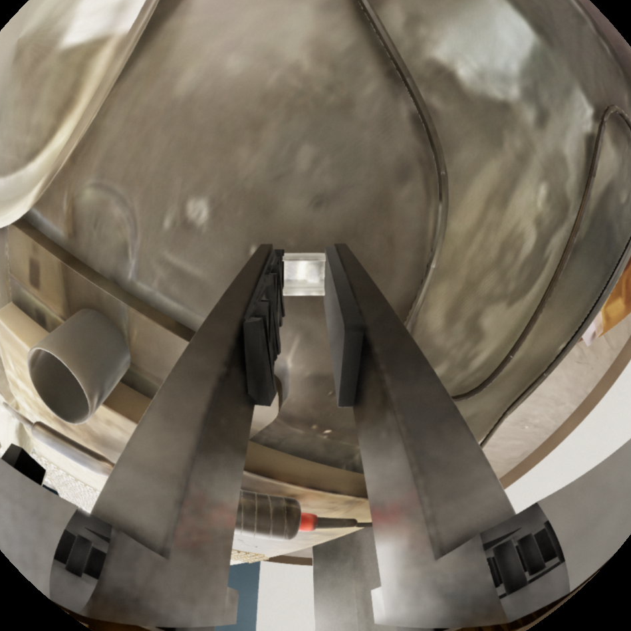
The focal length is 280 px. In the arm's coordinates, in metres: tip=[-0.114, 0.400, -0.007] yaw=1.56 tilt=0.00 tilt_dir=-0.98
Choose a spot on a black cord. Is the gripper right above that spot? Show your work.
Black cord: pixel (468, 395)
Where the gripper would land: (304, 246)
Offset right in the picture ≈ 0.107 m
Offset up in the picture ≈ -0.095 m
Picture right, in the arm's axes = (cos(yaw), sin(yaw)) = (cos(1.56), sin(1.56)) = (0.011, 1.000)
Picture up, in the arm's axes = (-sin(yaw), cos(yaw)) = (-1.000, 0.011)
Move = offset right * picture right + offset up * picture up = 0.107 * (0.011, 1.000) + (-0.095) * (-1.000, 0.011) = (0.096, 0.106) m
Goal = tip + move = (-0.114, 0.400) + (0.096, 0.106) = (-0.018, 0.506) m
Length of the move = sqrt(0.096^2 + 0.106^2) = 0.143 m
Lined up (within 0.02 m)? 0.143 >= 0.02, so no
